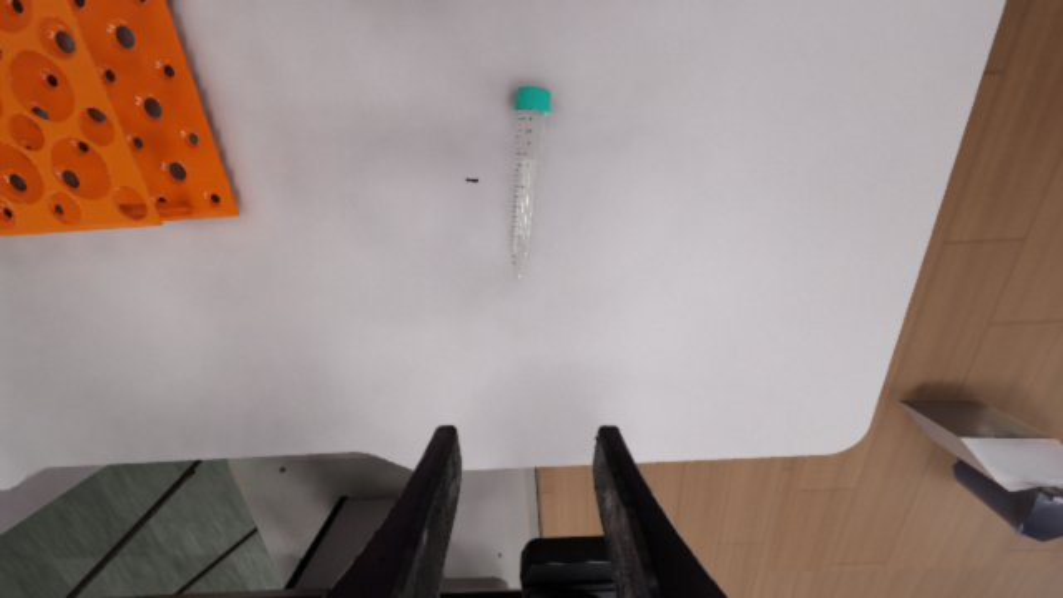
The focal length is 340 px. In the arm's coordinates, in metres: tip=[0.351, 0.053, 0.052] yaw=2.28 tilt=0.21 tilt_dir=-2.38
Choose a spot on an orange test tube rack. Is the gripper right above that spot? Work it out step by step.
Orange test tube rack: at (115, 186)
Going straight down, the gripper lands at: (532, 300)
Offset right in the picture ~ -0.214 m
Offset up in the picture ~ 0.081 m
Picture right, in the arm's axes = (cos(yaw), sin(yaw)) = (cos(2.28), sin(2.28)) = (-0.651, 0.759)
Picture up, in the arm's axes = (-sin(yaw), cos(yaw)) = (-0.759, -0.651)
Move = offset right * picture right + offset up * picture up = -0.214 * (-0.651, 0.759) + 0.081 * (-0.759, -0.651) = (0.078, -0.215) m
Goal = tip + move = (0.351, 0.053) + (0.078, -0.215) = (0.429, -0.162) m
Length of the move = sqrt(0.078**2 + (-0.215)**2) = 0.229 m
Lined up (within 0.02 m)? 0.229 >= 0.02, so no
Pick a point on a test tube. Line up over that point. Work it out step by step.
Test tube: at (525, 147)
Going straight down, the gripper lands at: (532, 300)
Offset right in the picture ~ -0.004 m
Offset up in the picture ~ 0.103 m
Picture right, in the arm's axes = (cos(yaw), sin(yaw)) = (cos(2.28), sin(2.28)) = (-0.651, 0.759)
Picture up, in the arm's axes = (-sin(yaw), cos(yaw)) = (-0.759, -0.651)
Move = offset right * picture right + offset up * picture up = -0.004 * (-0.651, 0.759) + 0.103 * (-0.759, -0.651) = (-0.076, -0.070) m
Goal = tip + move = (0.351, 0.053) + (-0.076, -0.070) = (0.275, -0.017) m
Length of the move = sqrt((-0.076)**2 + (-0.070)**2) = 0.103 m
Already lined up (within 0.02 m)? 0.103 >= 0.02, so no
